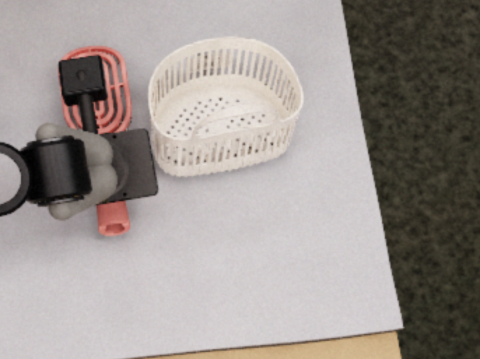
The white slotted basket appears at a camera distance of 1.39 m.
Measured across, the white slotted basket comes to 0.17 m.
